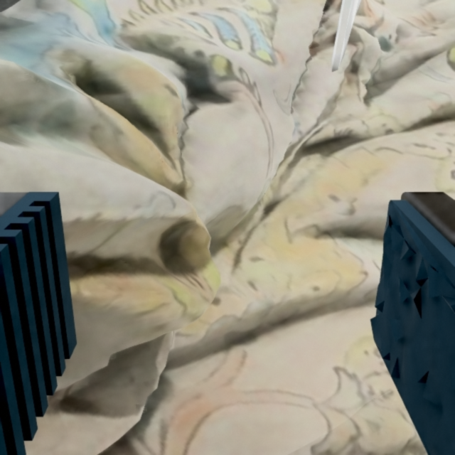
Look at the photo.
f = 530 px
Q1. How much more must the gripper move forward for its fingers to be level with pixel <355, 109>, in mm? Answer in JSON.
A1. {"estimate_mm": 304}

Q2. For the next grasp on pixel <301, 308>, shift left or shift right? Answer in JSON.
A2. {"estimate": "right"}

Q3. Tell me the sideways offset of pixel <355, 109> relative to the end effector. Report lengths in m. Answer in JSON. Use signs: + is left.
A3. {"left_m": -0.092}

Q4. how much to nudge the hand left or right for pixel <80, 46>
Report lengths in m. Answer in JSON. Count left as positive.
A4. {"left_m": 0.063}

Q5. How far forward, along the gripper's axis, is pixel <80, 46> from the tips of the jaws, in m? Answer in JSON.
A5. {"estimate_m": 0.181}

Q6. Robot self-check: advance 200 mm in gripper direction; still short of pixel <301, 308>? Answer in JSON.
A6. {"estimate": false}

